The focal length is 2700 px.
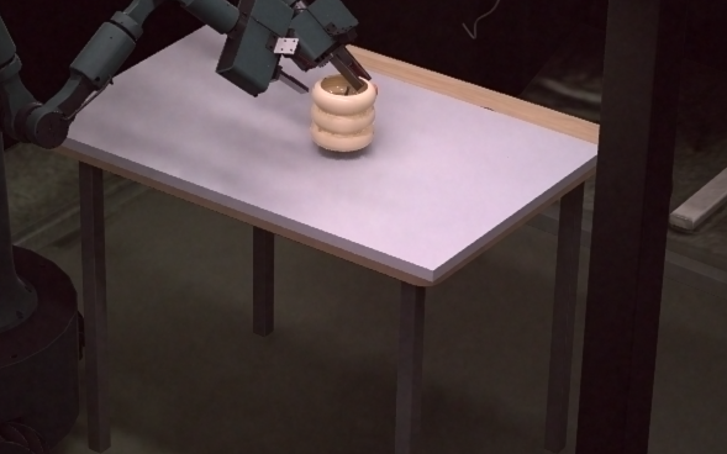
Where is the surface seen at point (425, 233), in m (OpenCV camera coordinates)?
(0.095, 0.011, 4.174)

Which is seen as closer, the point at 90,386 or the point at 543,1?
the point at 90,386

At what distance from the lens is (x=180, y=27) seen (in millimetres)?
6107

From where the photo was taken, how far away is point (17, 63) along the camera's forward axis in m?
4.012

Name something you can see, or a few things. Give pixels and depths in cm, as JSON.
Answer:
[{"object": "cream stacked ring pot", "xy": [336, 123], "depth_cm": 433.8}]

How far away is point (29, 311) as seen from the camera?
183.25 inches

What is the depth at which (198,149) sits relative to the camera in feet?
14.422

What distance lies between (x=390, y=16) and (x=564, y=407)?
1.341 meters

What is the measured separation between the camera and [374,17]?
582.8 cm

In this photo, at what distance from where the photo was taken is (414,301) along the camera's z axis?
4183mm

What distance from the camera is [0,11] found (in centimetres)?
558.4

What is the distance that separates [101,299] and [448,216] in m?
0.723

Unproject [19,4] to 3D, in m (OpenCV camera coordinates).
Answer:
(-0.717, -0.464, 5.622)

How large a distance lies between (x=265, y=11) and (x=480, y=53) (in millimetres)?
1752

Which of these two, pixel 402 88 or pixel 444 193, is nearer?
pixel 444 193

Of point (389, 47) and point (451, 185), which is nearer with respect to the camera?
point (451, 185)

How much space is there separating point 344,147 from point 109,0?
65.29 inches

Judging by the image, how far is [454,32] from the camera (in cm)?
582.4
